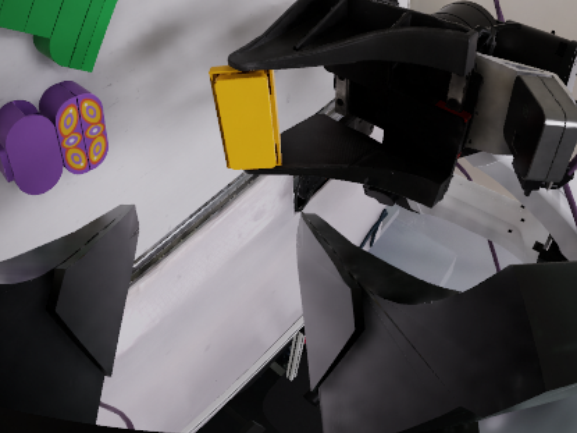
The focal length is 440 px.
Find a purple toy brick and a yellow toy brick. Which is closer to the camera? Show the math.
Purple toy brick: at (85, 98), depth ≈ 29.0 cm
Yellow toy brick: at (257, 121), depth ≈ 22.8 cm
Depths: 22.8 < 29.0
Closer to the camera: yellow toy brick
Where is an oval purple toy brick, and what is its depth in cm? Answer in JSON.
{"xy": [22, 156], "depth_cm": 27.3}
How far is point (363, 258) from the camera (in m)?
0.10
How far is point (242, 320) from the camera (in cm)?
72.8
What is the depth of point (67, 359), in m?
0.09
